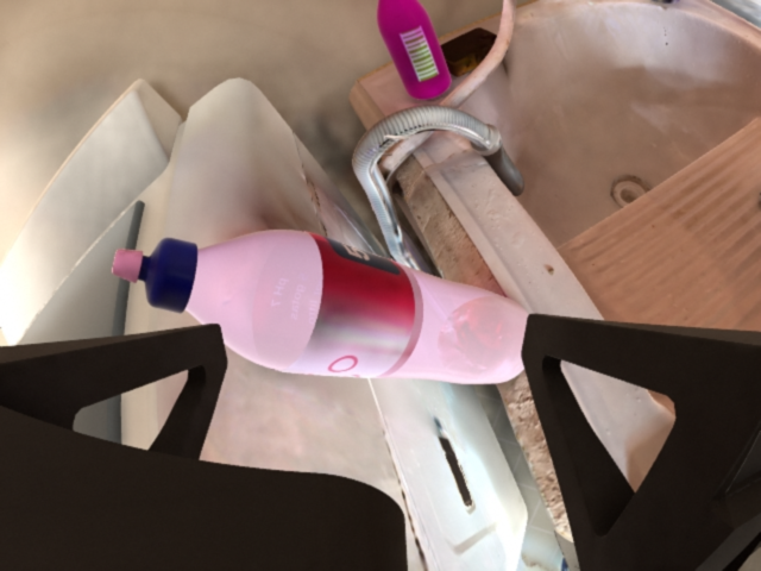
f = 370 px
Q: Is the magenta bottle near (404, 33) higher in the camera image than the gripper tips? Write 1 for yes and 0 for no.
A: 1.
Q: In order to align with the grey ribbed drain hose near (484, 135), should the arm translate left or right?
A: Right, judging by the image.
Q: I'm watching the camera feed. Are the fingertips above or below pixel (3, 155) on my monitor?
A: In the shot, the fingertips are below pixel (3, 155).
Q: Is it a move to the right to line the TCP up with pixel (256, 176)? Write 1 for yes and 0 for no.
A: 0
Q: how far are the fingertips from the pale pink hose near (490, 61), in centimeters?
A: 40 centimeters from the fingertips.
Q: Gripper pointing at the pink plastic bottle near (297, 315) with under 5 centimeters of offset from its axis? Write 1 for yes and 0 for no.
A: 1
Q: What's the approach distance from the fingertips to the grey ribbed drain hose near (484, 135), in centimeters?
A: That'd be 27 centimeters.
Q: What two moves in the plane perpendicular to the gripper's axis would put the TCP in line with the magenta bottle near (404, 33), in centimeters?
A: Shift 3 centimeters to the right and 19 centimeters up.
